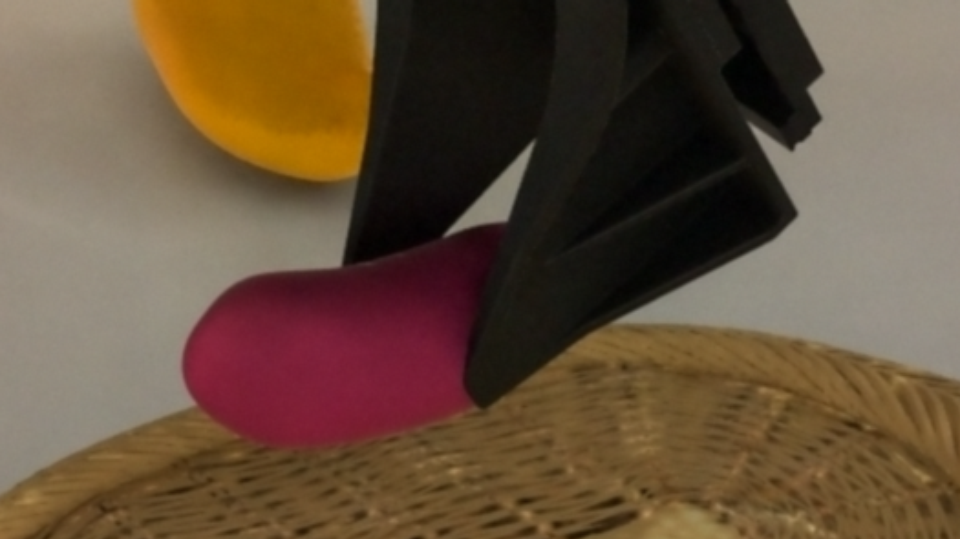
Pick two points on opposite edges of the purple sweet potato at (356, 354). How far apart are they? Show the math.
Real span ≈ 3.8 cm
Endpoints: (337, 266), (375, 438)
Apparent span = √((375 - 337)² + (438 - 266)²) = 176 px
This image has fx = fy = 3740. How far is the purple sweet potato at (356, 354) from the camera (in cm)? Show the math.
Depth = focal length · real span / apparent span = 3740 · 3.8 / 176 = 80.8 cm
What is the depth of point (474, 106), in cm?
83.4
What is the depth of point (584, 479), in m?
0.851
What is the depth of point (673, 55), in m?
0.773
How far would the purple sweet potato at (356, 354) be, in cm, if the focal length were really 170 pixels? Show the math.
Depth = focal length · real span / apparent span = 170 · 3.8 / 176 = 3.7 cm
